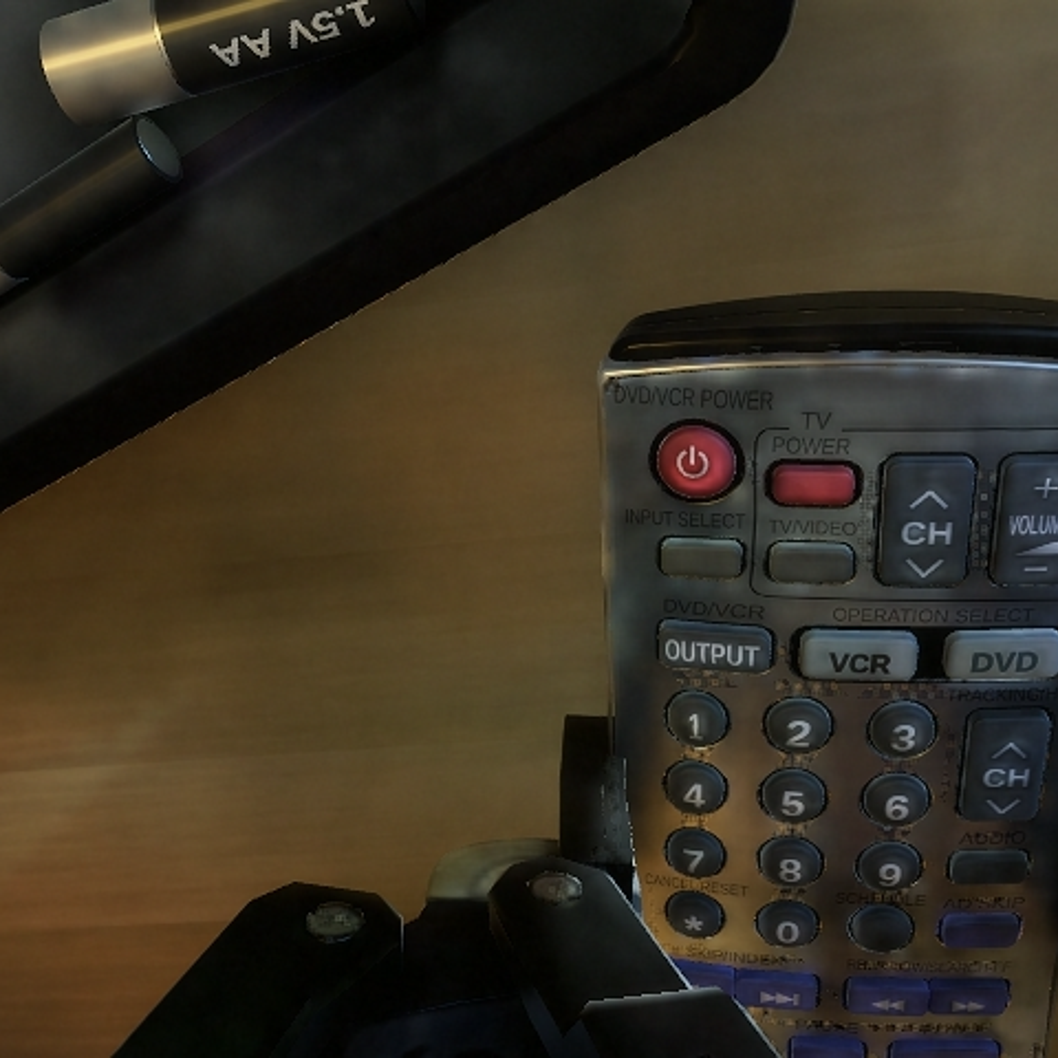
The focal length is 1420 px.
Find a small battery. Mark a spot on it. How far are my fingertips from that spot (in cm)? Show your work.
Where the fingertips would meet: at (825, 798), depth: about 16.8 cm
Small battery: at (100, 188), depth: about 19.2 cm
Ahead = object depth - fingertip depth = 19.2 - 16.8 = 2.4 cm
Right of the fingertips: about -9.3 cm
Down from the fingertips: about -7.8 cm
Total distance = sqrt(ahead^2 + right^2 + down^2) = sqrt(2.4^2 + (-9.3)^2 + (-7.8)^2) = 12.4 cm
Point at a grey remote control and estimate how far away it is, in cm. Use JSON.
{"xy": [913, 657], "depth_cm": 13.8}
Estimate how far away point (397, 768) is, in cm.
26.0
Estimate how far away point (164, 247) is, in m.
0.19
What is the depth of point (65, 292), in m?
0.20
